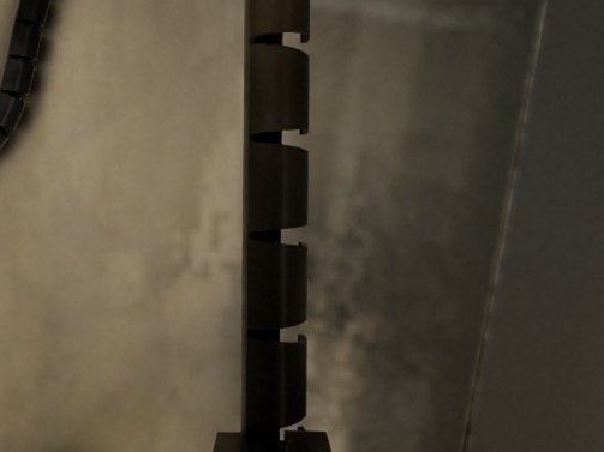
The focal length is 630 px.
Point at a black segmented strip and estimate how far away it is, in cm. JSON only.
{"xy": [279, 169], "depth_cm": 9.7}
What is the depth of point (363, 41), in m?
0.253
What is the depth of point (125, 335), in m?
0.252
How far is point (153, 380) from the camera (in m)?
0.251
